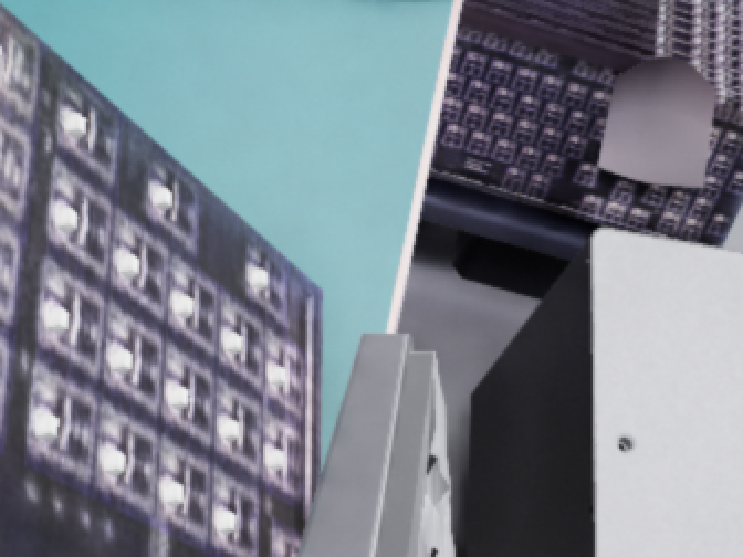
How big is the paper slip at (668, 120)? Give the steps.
Physical span ≈ 7.7 cm
Edge pixels: (608, 109), (711, 129)
Span in pixels = √((711 − 608)² + (129 − 109)²) = 105 px
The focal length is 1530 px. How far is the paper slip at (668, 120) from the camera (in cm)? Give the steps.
Distance = focal length × physical span / span in pixels = 1530 × 7.7 / 105 = 112.2 cm
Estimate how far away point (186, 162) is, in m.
0.39
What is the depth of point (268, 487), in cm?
31.7
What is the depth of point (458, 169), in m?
1.11
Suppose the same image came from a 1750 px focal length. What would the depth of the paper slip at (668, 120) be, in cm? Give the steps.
Distance = focal length × physical span / span in pixels = 1750 × 7.7 / 105 = 128.3 cm
